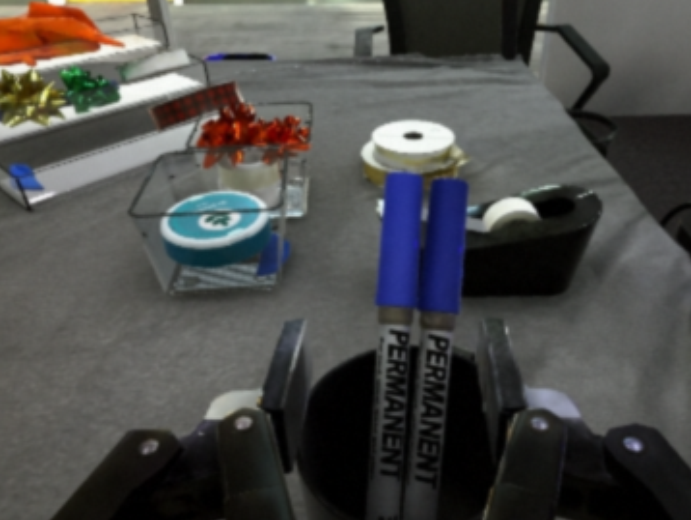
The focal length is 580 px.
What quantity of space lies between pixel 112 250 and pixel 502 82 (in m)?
0.59

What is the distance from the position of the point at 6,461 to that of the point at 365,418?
21.1cm

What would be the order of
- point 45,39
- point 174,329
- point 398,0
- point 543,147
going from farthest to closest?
point 398,0 → point 45,39 → point 543,147 → point 174,329

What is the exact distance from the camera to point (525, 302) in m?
0.42

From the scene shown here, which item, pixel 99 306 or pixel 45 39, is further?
pixel 45 39

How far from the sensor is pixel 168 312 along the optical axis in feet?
1.42

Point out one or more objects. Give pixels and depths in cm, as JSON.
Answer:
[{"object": "gold ribbon bow", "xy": [26, 84], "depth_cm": 62.6}, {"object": "crumpled orange cloth", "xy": [6, 31], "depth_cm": 66.4}, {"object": "red ribbon bow", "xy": [232, 136], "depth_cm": 49.2}, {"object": "clear case", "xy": [174, 182], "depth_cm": 48.3}]

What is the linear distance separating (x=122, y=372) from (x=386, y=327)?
0.23m

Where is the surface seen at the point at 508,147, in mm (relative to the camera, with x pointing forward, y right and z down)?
(641, 184, -126)

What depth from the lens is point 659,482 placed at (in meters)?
0.11

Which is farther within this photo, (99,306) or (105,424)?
(99,306)

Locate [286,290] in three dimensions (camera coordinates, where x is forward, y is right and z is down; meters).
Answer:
(0.446, -0.043, 0.023)

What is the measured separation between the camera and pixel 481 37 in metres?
1.55

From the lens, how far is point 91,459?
13.13 inches

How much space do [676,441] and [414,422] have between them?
0.612 feet

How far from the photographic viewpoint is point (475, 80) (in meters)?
0.84

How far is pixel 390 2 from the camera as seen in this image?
146.8 centimetres

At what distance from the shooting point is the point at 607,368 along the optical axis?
1.182ft
